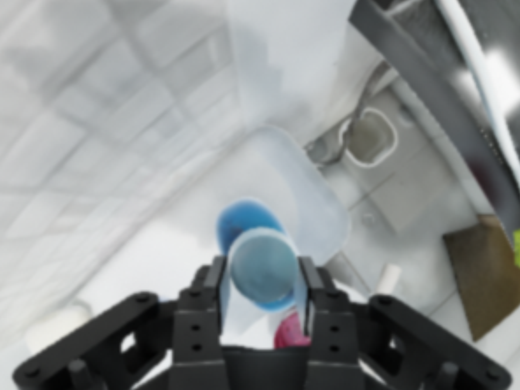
**how far is the hand from the white toothbrush near (489, 95) at the finger tips
Tell me briefly.**
Looks like 17.0 centimetres.

